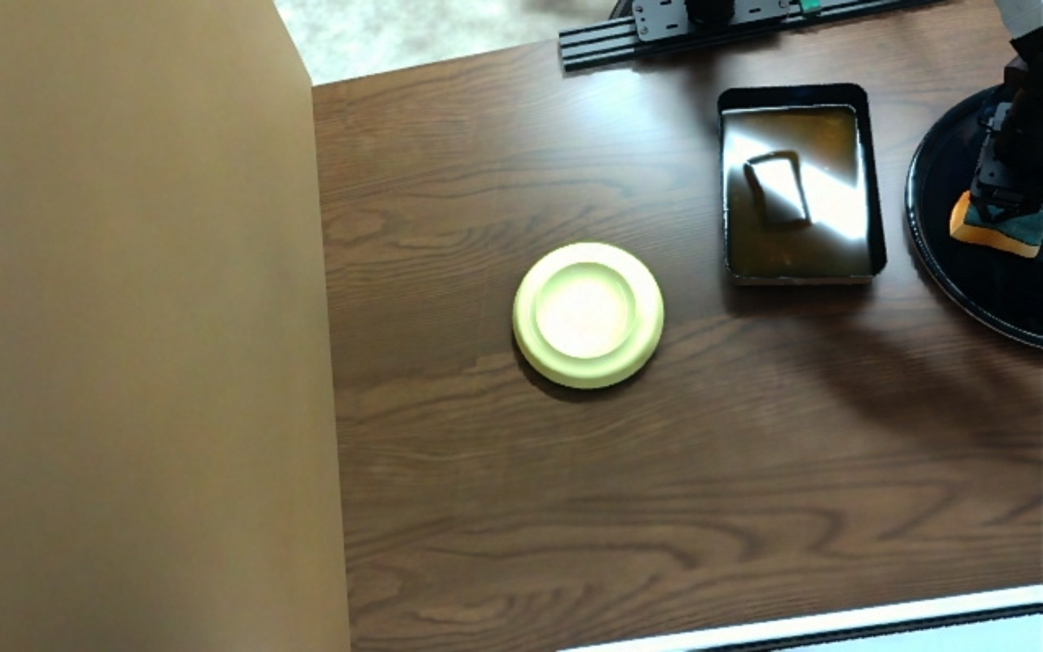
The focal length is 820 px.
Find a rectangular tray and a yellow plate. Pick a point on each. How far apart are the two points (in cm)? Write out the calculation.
Rectangular tray: pixel (787, 183), depth ≈ 103.8 cm
Yellow plate: pixel (577, 289), depth ≈ 99.8 cm
Difference in the image plane ≈ 30.0 cm
Depth difference = 103.8 − 99.8 = 4.0 cm
Straight-line distance = √(difference in the image plane² + depth difference²) = √(30.0² + 4.0²) = 30.3 cm
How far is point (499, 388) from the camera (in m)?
1.01
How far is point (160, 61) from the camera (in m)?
0.68
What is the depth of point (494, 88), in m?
1.16
